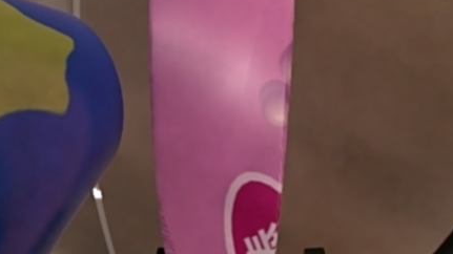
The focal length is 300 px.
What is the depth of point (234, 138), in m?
0.066
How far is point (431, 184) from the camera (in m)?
0.214
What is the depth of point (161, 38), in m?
0.060
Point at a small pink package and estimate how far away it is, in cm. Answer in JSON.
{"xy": [217, 148], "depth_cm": 6.7}
